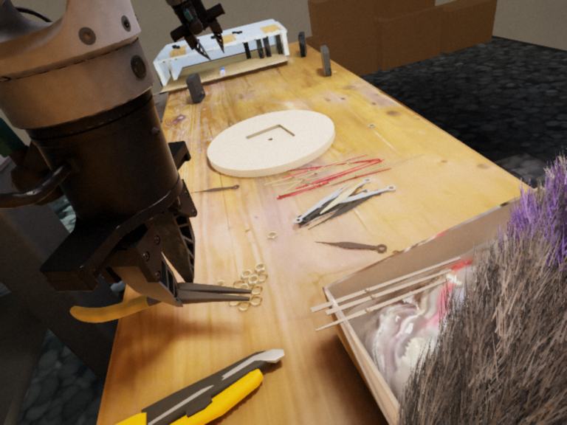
How far does the camera sit from the feather duster at (497, 370) in m? No need to be exact.
Around 0.14 meters.
ok so the dark grey block at (326, 67) and the utility knife at (236, 378), which one is further away from the camera in this shot
That's the dark grey block.
Compared with the spot at (200, 52), is the yellow handled pliers at (93, 316) farther from the camera?
no
If you measured from the camera, would the spot at (428, 291) or the spot at (63, 70) be closer?
It's the spot at (63, 70).
